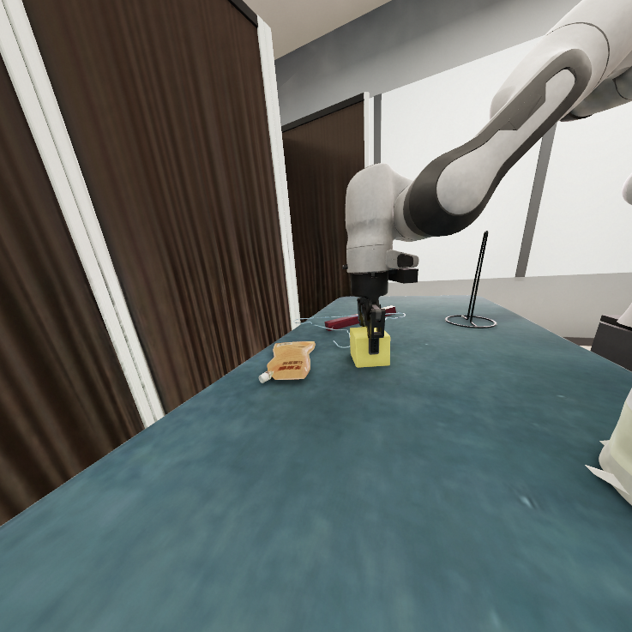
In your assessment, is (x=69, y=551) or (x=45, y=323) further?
(x=45, y=323)

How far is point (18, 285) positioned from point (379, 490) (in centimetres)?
62.8

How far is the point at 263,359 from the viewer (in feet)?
1.585

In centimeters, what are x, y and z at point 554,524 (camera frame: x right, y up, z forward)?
(19.6, -17.2, 16.2)

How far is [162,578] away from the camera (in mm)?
144

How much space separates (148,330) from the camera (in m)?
0.505

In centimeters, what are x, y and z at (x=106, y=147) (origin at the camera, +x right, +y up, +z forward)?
(-46.6, 37.3, 41.8)

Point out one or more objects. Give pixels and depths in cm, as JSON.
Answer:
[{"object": "yellow cube", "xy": [383, 355], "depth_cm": 40.8}, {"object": "orange spout pouch", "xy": [292, 362], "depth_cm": 41.6}]

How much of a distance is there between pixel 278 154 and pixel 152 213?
1.721 feet

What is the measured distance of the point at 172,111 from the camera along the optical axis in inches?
19.61

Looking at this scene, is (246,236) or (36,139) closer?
(36,139)

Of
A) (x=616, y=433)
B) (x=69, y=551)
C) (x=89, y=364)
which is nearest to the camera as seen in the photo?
(x=69, y=551)

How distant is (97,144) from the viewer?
407 mm

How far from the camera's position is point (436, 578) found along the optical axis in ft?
0.453

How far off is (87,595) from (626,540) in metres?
0.409

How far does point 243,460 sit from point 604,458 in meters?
0.382

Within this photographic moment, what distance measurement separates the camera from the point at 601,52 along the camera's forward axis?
25.8 cm

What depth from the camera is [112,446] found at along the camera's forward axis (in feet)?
1.429
